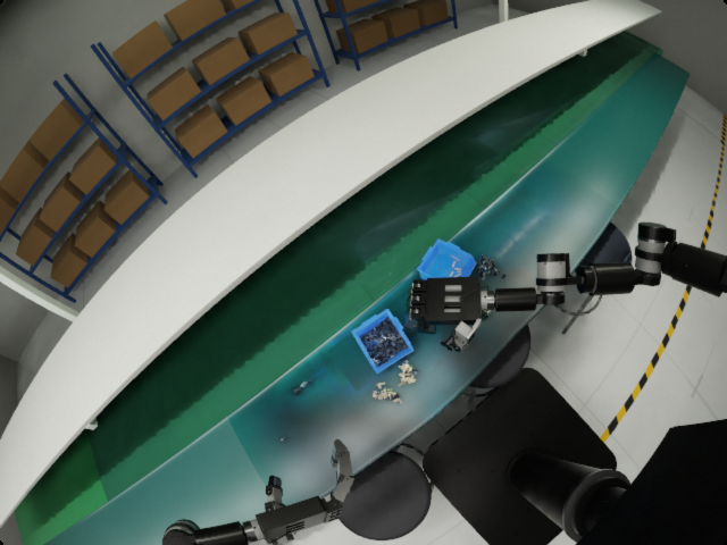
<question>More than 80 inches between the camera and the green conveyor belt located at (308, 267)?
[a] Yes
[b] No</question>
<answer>b</answer>
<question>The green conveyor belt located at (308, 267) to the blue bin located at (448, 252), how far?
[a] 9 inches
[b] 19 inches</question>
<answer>b</answer>
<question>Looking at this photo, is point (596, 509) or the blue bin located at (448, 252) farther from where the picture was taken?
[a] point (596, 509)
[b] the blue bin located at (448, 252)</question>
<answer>b</answer>
